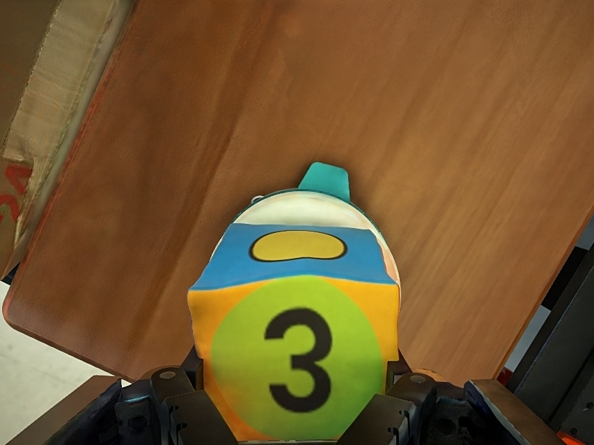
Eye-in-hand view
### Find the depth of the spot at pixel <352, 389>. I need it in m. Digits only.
0.157

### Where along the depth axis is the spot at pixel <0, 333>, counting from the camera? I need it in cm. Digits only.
112.2

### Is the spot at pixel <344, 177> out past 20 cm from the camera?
yes

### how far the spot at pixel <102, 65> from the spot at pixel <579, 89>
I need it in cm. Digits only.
33.8

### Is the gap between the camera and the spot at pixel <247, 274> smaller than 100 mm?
no

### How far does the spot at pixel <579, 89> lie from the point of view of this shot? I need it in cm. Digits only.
30.0

